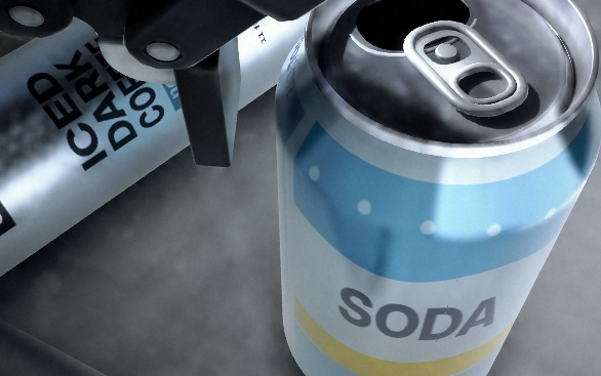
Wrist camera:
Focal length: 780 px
distance from camera to the spot at column 593, row 182: 0.276 m
the spot at column 567, row 306 range from camera: 0.248 m
measured depth of the spot at column 301, row 46: 0.155 m
